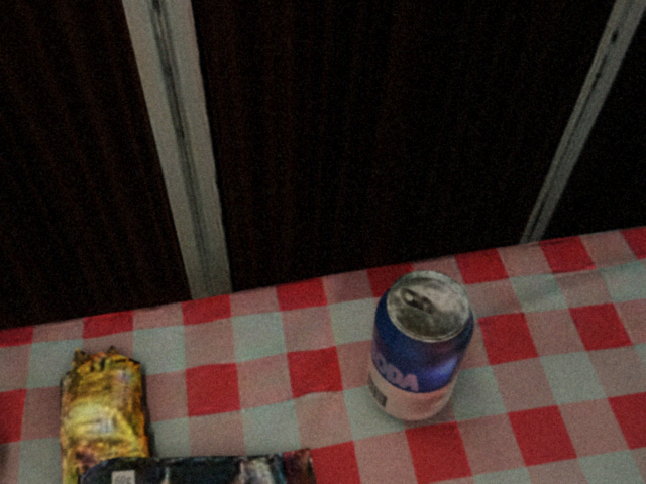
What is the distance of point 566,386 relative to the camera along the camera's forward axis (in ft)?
1.713

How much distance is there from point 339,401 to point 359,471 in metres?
0.055

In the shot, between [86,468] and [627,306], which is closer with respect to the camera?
[86,468]

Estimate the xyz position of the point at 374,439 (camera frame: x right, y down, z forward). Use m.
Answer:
(0.038, 0.145, 0.494)

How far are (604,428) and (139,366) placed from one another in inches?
13.90

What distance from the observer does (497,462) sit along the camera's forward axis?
48.4 centimetres

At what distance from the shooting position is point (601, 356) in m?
0.539

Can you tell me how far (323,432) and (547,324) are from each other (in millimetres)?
208

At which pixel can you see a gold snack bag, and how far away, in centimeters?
(112, 419), 47.4 centimeters

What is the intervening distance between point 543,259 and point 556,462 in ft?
0.607

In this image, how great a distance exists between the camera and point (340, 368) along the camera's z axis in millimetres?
529

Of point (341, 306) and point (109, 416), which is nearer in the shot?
point (109, 416)

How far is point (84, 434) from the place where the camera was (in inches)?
18.48

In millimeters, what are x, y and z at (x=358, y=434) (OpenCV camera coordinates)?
(26, 142, 496)

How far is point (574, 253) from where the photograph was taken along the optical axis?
603 millimetres

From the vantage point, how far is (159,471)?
0.446 meters

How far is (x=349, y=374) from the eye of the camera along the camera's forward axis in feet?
1.726

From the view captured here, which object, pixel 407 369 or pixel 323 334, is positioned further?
pixel 323 334
